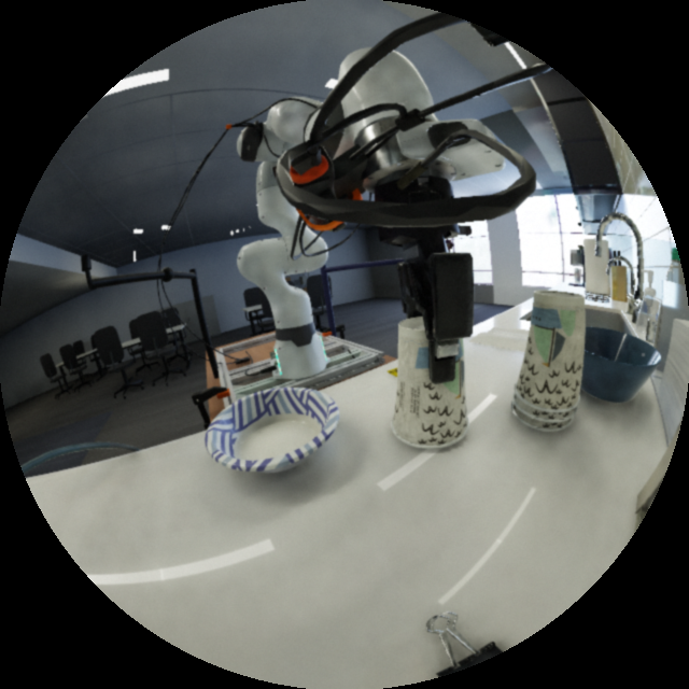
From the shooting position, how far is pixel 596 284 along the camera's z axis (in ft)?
2.264

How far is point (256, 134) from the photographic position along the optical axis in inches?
14.49

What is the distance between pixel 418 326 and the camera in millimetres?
239

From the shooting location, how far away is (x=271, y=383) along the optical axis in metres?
0.659

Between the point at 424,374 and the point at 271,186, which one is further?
the point at 271,186

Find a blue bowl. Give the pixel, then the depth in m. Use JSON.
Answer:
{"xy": [608, 355], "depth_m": 0.223}

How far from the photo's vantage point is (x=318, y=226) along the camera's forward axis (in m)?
0.201

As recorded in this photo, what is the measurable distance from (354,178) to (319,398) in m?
0.235

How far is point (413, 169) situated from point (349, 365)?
0.608 metres

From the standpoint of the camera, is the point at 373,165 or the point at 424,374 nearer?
the point at 373,165

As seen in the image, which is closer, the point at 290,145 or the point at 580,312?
the point at 580,312

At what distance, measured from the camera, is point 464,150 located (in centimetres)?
10.9

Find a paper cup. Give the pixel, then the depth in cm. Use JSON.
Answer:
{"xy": [558, 324], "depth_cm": 15.9}

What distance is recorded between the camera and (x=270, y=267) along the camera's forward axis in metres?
0.556

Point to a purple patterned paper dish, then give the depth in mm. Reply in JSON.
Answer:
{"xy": [249, 431], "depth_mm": 270}

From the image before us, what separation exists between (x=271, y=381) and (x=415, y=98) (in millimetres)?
681

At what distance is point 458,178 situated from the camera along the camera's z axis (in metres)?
0.166

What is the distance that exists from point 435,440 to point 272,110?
617 millimetres

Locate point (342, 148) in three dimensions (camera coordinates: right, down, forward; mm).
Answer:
(-2, -206, 191)

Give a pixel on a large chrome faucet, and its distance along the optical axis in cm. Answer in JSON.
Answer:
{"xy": [596, 251], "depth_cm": 48.4}

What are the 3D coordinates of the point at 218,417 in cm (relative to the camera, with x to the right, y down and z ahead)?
(-14.9, 8.6, 24.6)
